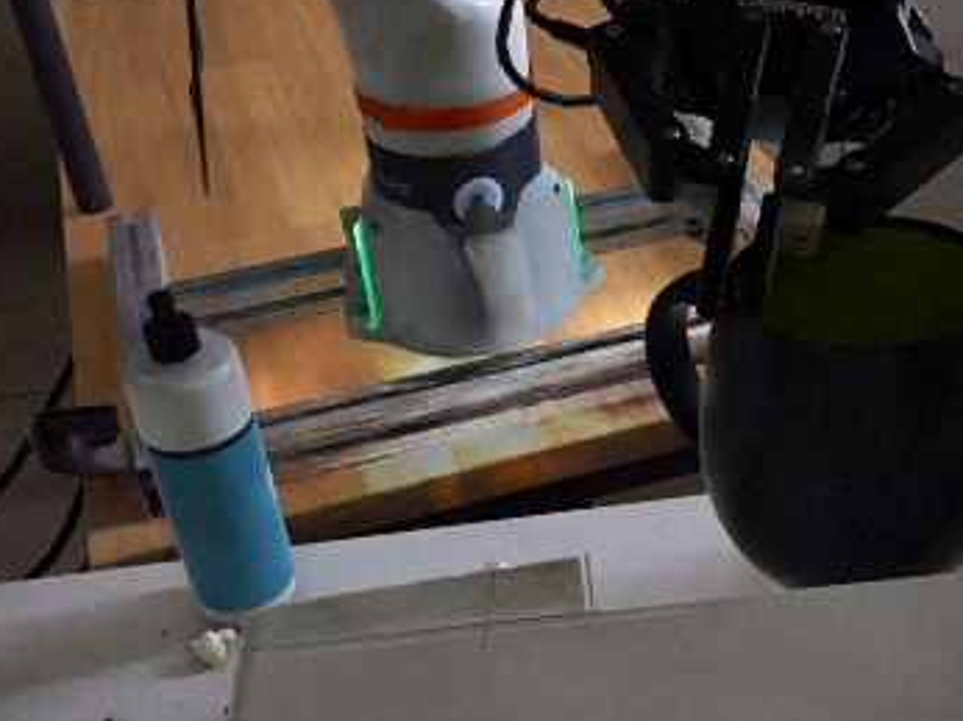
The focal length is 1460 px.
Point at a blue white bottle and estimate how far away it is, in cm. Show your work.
Pixel: (193, 482)
Endpoints: (158, 493), (266, 462)
Apparent span = √((266 − 158)² + (493 − 462)²) = 112 px
Actual span ≈ 6.1 cm
Distance = focal length × actual span / apparent span = 1460 × 6.1 / 112 = 79.5 cm
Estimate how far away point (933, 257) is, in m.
0.48
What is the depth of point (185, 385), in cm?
76.1
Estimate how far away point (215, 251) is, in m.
1.24
